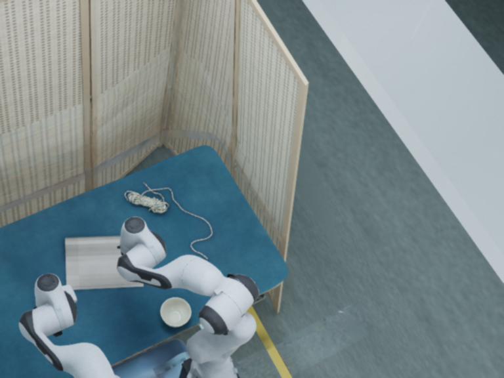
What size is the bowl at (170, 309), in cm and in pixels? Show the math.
Real span ≈ 12.2 cm
Edge pixels: (164, 322), (186, 301)
Span in the image = √((186 − 164)² + (322 − 301)²) = 30 px
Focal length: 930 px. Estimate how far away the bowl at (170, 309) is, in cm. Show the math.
Distance from the camera = focal length × real span / span in the image = 930 × 12.2 / 30 = 378.2 cm
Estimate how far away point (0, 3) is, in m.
3.039
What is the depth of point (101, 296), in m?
3.603
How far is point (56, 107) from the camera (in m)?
3.707
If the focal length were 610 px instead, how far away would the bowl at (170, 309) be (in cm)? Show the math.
Distance from the camera = focal length × real span / span in the image = 610 × 12.2 / 30 = 248.1 cm
